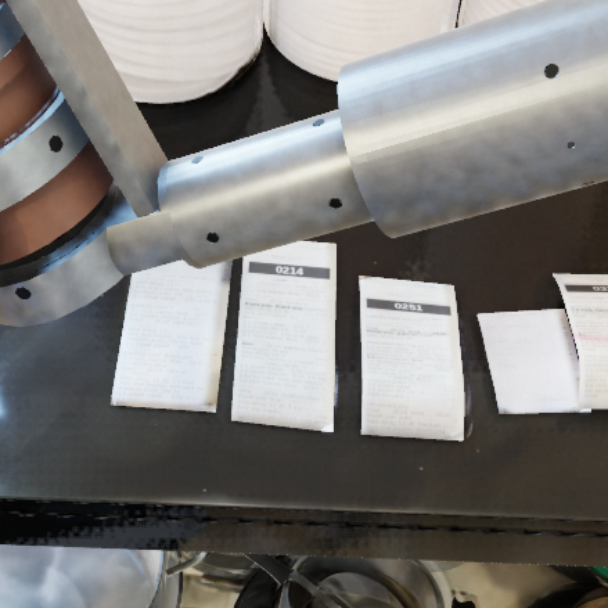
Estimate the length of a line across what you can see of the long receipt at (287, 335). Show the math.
Real size ≈ 7.7 cm
Edge pixels: (238, 334), (334, 337)
Size in pixels = √((334 - 238)² + (337 - 334)²) = 96 px
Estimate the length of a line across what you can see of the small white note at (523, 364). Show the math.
Real size ≈ 7.4 cm
Edge pixels: (490, 372), (576, 353)
Size in pixels = √((576 - 490)² + (372 - 353)²) = 88 px
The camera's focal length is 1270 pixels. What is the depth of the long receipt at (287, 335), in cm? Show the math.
Depth = focal length · real size / size in pixels = 1270 · 7.7 / 96 = 101.9 cm
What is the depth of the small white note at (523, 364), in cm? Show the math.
Depth = focal length · real size / size in pixels = 1270 · 7.4 / 88 = 106.8 cm
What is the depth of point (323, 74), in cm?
116.8
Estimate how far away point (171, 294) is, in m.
1.025
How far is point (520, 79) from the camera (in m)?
0.465
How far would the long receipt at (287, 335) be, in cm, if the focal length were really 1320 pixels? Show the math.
Depth = focal length · real size / size in pixels = 1320 · 7.7 / 96 = 105.9 cm
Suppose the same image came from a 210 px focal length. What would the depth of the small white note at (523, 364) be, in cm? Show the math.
Depth = focal length · real size / size in pixels = 210 · 7.4 / 88 = 17.7 cm
